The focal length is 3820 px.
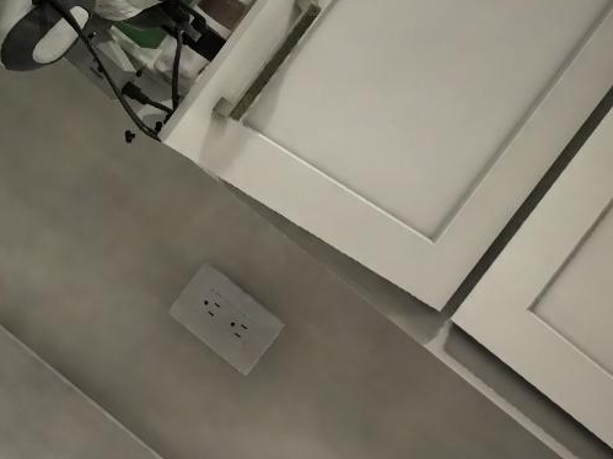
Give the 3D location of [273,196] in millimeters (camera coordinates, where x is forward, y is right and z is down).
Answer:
(3761, -33, -32)

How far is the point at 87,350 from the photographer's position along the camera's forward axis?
4321mm

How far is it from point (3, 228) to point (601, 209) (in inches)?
31.87

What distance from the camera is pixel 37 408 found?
431.5 centimetres

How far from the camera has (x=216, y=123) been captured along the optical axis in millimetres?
3701

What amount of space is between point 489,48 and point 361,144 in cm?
15.8

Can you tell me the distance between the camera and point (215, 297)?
4.28 m

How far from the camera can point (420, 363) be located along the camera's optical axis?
423.0cm

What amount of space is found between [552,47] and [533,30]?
3.0 centimetres

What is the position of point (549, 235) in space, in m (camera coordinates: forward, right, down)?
(3.863, 0.246, 0.006)

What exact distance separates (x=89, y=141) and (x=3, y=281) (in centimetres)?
18.9

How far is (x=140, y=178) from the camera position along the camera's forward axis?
4304 millimetres

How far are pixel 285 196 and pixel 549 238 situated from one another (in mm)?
286

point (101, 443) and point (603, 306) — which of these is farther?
point (101, 443)

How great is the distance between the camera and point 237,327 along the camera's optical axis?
4.27m

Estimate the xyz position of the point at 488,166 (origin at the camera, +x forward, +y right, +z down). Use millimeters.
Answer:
(3845, 183, -64)

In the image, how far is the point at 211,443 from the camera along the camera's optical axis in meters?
4.29

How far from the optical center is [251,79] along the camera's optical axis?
3.69m

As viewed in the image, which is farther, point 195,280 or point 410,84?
point 195,280

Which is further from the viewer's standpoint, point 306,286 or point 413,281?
point 306,286

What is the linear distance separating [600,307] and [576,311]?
0.95 inches
